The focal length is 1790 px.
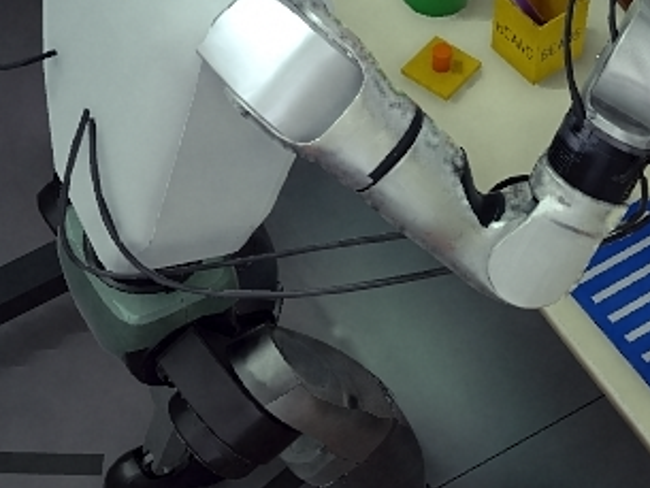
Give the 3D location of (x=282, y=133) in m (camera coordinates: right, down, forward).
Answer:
(-0.025, -0.066, 1.064)

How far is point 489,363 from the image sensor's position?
2181 millimetres

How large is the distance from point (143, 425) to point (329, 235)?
35.4 cm

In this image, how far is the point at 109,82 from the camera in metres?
1.154

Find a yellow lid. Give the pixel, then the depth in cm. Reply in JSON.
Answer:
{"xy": [437, 73], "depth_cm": 142.0}

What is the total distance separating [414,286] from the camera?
224.9cm

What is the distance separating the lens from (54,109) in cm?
129.1

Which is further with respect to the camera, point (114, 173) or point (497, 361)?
point (497, 361)

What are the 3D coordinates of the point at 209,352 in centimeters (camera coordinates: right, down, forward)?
(-8.9, 8.4, 138.6)

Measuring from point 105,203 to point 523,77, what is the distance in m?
0.387

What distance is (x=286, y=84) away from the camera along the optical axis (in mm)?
1055

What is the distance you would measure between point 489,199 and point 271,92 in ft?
0.547

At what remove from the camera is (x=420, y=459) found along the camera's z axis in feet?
5.240

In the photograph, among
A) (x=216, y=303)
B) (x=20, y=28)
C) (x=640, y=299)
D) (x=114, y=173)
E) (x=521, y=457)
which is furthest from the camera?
(x=20, y=28)

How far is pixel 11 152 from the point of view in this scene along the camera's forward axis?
2.381 m

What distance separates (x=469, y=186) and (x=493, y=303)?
3.738 feet

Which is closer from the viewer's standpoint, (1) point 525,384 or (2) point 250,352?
(2) point 250,352

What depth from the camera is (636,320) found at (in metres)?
1.288
